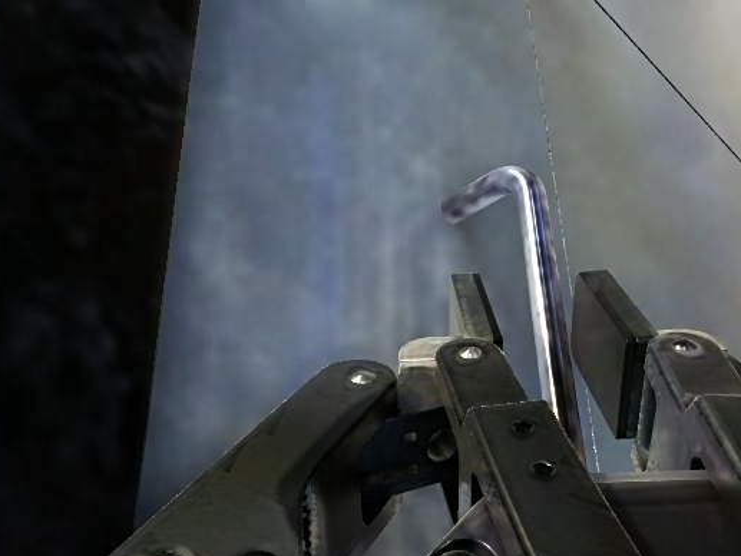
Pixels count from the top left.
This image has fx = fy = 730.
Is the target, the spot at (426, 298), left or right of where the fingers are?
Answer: left
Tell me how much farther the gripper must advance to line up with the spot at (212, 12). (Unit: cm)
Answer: 3.5 centimeters
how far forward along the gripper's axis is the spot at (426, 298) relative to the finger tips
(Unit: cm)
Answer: 2.4 centimeters
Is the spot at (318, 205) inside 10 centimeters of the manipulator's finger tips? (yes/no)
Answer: yes
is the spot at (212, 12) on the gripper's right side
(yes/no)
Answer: no
